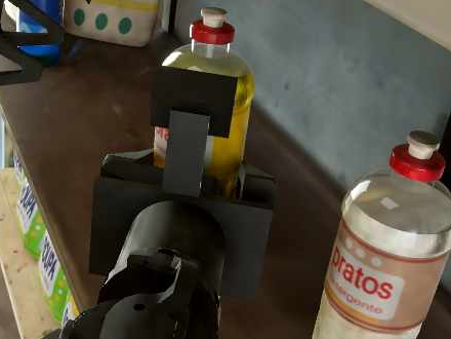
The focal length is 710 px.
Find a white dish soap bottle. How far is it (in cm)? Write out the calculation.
Position in the image: (408, 266)
Endpoints: (331, 255), (439, 279)
Apparent size = sqrt((439 - 331)^2 + (279 - 255)^2) = 111 px
Physical size: about 6.0 cm
Depth = focal length * physical size / apparent size = 710 * 6.0 / 111 = 38.4 cm
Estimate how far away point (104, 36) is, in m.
1.07
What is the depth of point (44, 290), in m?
1.02
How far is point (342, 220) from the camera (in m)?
0.39
